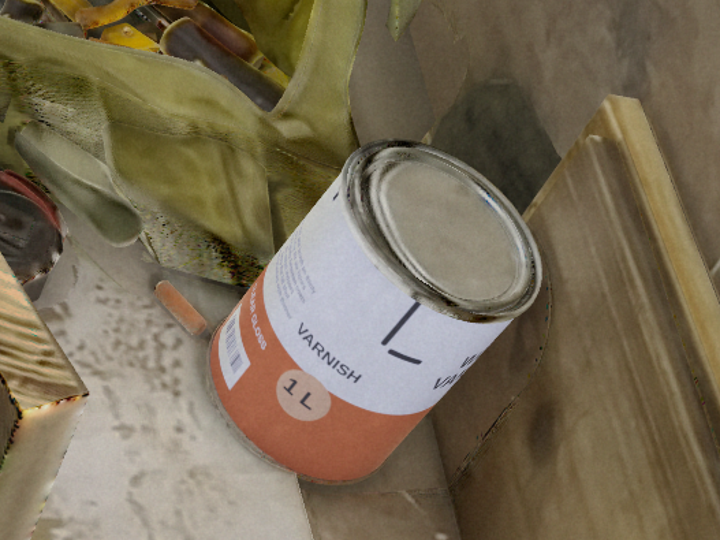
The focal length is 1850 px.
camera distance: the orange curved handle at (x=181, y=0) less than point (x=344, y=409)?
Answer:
No
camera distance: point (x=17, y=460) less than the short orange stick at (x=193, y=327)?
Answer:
Yes
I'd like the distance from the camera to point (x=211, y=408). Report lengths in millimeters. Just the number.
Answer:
902
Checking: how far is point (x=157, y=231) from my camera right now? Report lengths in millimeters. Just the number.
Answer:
917
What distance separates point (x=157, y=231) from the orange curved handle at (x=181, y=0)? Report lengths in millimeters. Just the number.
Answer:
169
